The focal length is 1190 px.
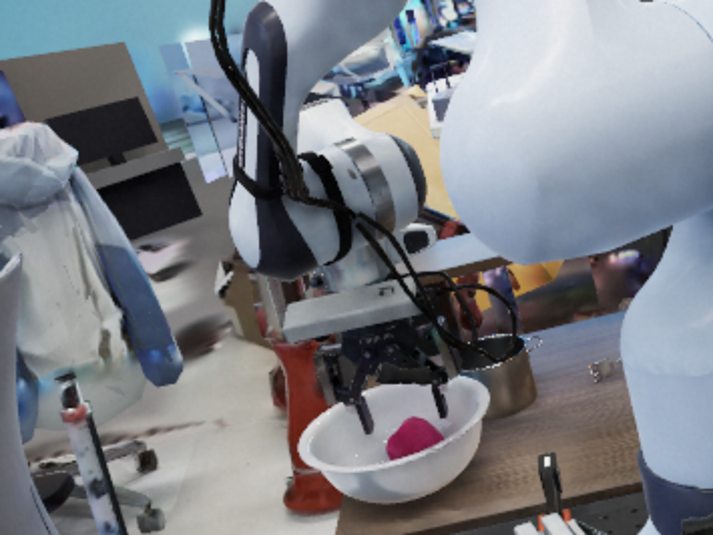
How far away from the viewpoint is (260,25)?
0.94 metres

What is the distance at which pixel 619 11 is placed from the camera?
0.56m

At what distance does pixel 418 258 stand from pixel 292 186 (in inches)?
23.96

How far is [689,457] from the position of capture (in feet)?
2.02

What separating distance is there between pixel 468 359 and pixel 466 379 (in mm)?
115

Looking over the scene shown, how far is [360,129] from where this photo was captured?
3.655 ft

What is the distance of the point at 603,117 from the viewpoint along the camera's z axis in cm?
53.5

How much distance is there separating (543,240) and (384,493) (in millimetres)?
683

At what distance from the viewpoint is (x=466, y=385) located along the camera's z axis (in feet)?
4.21

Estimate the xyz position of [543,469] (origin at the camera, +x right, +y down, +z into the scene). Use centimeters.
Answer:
(16.6, 18.0, 104.2)

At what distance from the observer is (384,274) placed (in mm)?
1183

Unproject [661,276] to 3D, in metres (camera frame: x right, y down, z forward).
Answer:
(0.168, 0.005, 0.645)

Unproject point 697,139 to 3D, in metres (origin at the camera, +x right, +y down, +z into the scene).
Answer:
(0.159, -0.060, 0.549)

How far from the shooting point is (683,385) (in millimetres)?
600

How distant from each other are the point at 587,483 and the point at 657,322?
56.7 centimetres

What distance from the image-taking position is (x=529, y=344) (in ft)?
4.99

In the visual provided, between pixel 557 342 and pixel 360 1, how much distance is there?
0.70 meters
